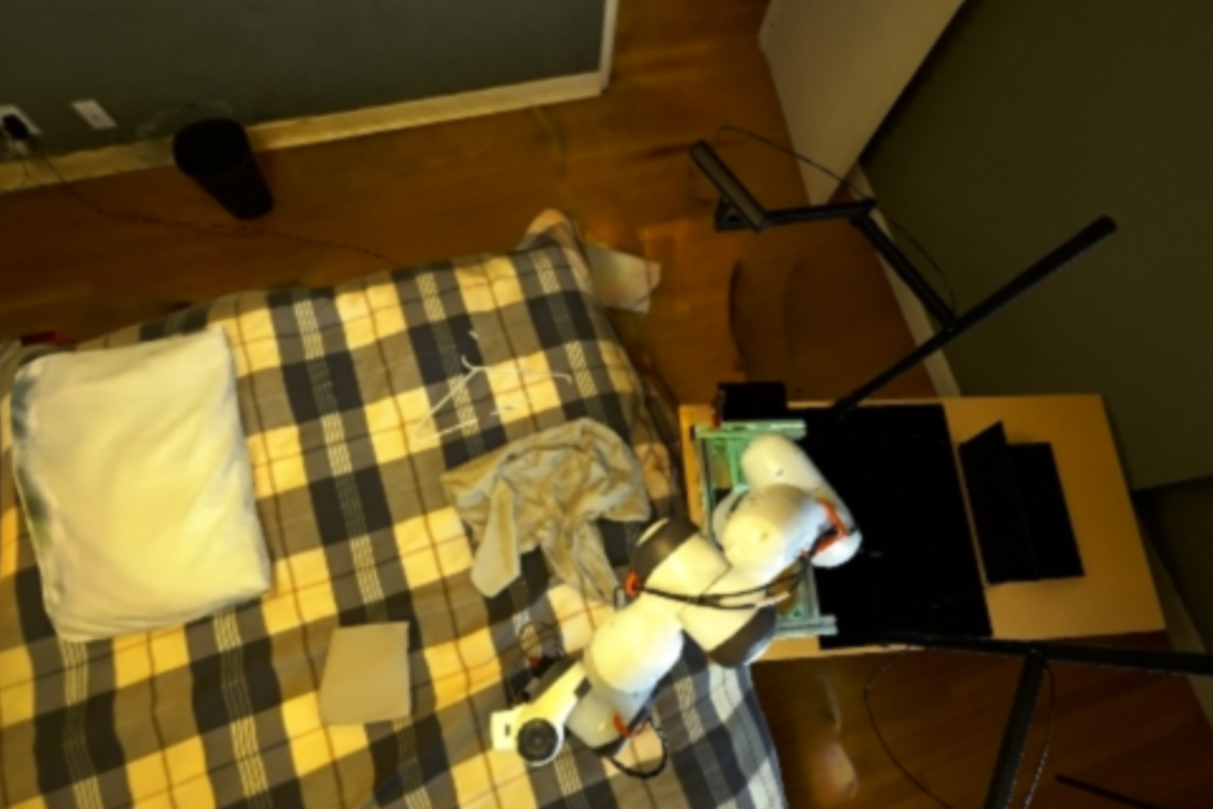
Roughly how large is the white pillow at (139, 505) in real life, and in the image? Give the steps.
Real size ≈ 64.7 cm
Edge pixels: (112, 348), (161, 628)
Apparent size = √((161 - 112)² + (628 - 348)²) = 284 px
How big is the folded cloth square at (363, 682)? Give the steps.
Real size ≈ 20.2 cm
Edge pixels: (362, 624), (365, 722)
Apparent size = √((365 - 362)² + (722 - 624)²) = 98 px
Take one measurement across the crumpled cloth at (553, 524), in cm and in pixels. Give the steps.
Real size ≈ 42.8 cm
Edge pixels: (477, 549), (646, 495)
Apparent size = √((646 - 477)² + (549 - 495)²) = 177 px
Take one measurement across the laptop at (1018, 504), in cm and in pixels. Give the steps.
Real size ≈ 33.9 cm
Edge pixels: (1000, 420), (1036, 581)
Apparent size = √((1036 - 1000)² + (581 - 420)²) = 165 px
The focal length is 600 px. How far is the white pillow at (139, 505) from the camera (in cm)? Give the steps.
Distance = focal length × real size / apparent size = 600 × 64.7 / 284 = 136.7 cm
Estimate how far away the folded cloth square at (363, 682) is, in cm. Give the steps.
Distance = focal length × real size / apparent size = 600 × 20.2 / 98 = 123.7 cm
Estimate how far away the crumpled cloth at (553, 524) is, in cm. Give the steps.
Distance = focal length × real size / apparent size = 600 × 42.8 / 177 = 145.1 cm
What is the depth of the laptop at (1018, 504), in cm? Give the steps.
Distance = focal length × real size / apparent size = 600 × 33.9 / 165 = 123.3 cm
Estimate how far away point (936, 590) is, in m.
1.425
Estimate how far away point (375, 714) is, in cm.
128.1
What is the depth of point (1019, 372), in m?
2.002
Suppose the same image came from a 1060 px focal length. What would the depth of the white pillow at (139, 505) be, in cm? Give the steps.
Distance = focal length × real size / apparent size = 1060 × 64.7 / 284 = 241.5 cm
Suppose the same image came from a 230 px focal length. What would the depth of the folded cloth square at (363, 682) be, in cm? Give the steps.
Distance = focal length × real size / apparent size = 230 × 20.2 / 98 = 47.4 cm
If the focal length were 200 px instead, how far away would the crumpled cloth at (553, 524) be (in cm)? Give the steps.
Distance = focal length × real size / apparent size = 200 × 42.8 / 177 = 48.4 cm
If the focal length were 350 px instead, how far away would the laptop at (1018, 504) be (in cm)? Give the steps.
Distance = focal length × real size / apparent size = 350 × 33.9 / 165 = 71.9 cm
